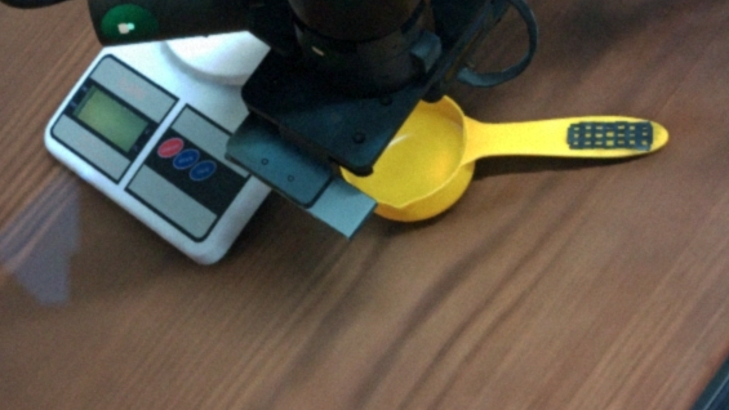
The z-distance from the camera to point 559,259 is 94.7cm.
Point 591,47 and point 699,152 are 9.1cm apart.
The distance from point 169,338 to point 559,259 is 20.7cm.
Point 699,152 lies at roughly 94.4cm from the camera.
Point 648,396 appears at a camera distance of 89.0cm.
